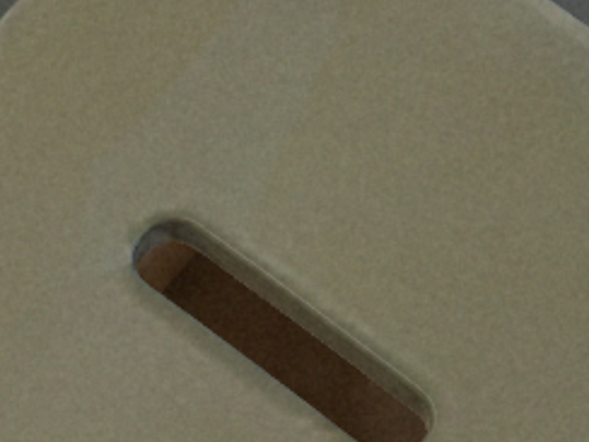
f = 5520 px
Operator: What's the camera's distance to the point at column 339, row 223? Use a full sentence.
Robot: The estimated depth of the point at column 339, row 223 from the camera is 35.7 in.
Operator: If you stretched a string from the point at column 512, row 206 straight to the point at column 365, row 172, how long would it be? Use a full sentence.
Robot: The point at column 365, row 172 lies at a distance from the point at column 512, row 206 of about 1.0 in.
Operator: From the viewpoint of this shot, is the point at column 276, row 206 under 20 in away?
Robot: no
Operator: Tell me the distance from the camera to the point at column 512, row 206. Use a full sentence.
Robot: The point at column 512, row 206 is at a depth of 35.7 in.
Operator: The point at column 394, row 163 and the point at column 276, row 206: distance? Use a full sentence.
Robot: The point at column 394, row 163 and the point at column 276, row 206 sit about 0.8 in from each other.
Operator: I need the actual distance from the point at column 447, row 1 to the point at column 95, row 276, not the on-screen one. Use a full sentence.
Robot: A straight line from the point at column 447, row 1 to the point at column 95, row 276 would be 3.0 in long.
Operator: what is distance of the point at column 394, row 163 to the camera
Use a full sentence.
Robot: The point at column 394, row 163 lies at roughly 35.8 in from the camera.
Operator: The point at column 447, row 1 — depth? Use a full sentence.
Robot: Measured from the camera, the point at column 447, row 1 is 36.3 in away.
